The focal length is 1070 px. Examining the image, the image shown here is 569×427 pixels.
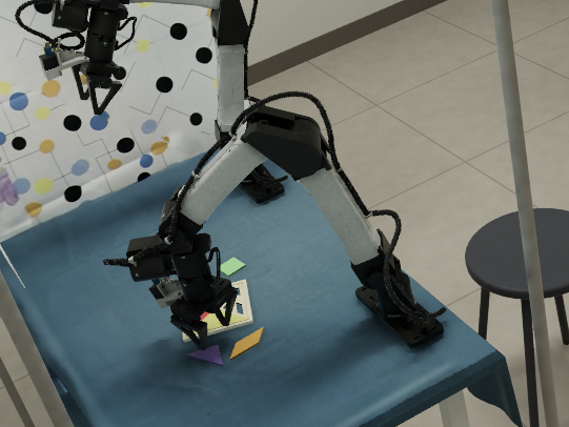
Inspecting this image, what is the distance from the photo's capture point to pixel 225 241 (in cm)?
221.9

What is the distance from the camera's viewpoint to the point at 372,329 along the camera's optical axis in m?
1.877

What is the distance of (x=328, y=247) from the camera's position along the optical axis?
2.116m

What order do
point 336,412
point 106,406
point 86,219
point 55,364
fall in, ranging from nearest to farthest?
1. point 336,412
2. point 106,406
3. point 55,364
4. point 86,219

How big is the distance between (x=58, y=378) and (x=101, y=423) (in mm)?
175

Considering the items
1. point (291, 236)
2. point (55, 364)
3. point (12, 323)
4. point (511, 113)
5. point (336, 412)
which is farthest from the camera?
point (291, 236)

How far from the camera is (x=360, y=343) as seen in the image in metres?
1.854

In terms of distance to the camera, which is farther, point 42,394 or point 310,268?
point 310,268

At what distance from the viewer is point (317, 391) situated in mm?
1778

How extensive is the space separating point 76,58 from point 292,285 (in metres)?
0.623

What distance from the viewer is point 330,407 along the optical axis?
68.48 inches

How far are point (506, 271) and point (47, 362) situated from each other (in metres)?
1.016

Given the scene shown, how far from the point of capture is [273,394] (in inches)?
70.71

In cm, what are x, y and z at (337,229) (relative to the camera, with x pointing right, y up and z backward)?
(8.7, -2.7, -176.6)

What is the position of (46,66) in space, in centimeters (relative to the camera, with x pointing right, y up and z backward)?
(-46.4, 28.7, -210.6)

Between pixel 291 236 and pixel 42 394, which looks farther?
pixel 291 236

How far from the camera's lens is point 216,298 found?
6.098 feet

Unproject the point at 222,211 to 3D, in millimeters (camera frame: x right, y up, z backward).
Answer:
(-134, 3, -2318)

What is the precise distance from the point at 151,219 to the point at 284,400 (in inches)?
28.14

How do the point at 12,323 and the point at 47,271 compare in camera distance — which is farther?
the point at 47,271

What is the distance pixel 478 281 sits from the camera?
239.0cm

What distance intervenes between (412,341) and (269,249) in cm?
45.5

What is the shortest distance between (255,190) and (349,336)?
55.9 centimetres
